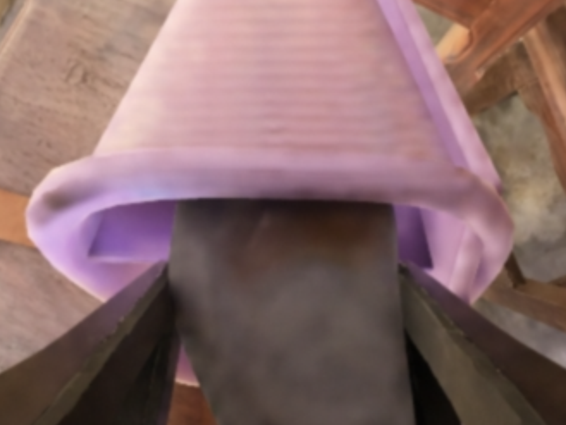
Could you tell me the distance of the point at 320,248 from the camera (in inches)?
3.56

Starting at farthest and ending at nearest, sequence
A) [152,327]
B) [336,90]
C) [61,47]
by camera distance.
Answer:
[61,47] → [336,90] → [152,327]

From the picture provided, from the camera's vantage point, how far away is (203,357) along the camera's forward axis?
0.08 m

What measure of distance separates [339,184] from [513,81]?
51.3 cm

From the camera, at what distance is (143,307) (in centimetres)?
7.4

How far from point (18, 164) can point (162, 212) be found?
337 mm

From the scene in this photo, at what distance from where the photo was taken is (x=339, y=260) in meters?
0.09

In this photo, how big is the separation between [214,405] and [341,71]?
0.09 metres

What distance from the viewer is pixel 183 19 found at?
13.3cm

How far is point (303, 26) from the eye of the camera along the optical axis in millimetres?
127

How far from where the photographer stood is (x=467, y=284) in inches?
4.66

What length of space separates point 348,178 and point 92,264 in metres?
0.08

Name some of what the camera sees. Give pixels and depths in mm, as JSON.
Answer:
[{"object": "flat dark grey scrap", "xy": [284, 295], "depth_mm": 85}, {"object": "pink plastic caddy", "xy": [214, 112], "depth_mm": 99}]

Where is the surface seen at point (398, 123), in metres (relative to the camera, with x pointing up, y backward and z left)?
(0.023, -0.106, -0.030)

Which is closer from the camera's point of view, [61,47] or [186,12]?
[186,12]

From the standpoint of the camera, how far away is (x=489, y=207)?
9.4cm

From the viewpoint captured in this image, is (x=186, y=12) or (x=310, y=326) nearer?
(x=310, y=326)

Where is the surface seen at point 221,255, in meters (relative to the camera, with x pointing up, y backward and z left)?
(-0.008, -0.088, 0.013)
